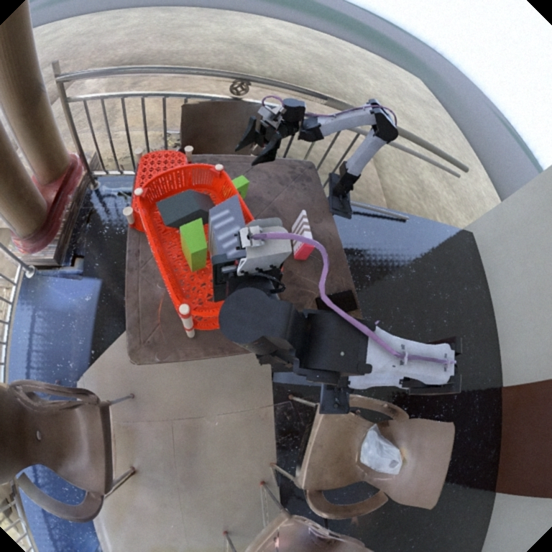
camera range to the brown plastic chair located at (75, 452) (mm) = 594
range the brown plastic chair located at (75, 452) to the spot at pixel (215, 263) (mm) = 1008
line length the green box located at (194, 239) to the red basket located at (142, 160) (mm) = 575
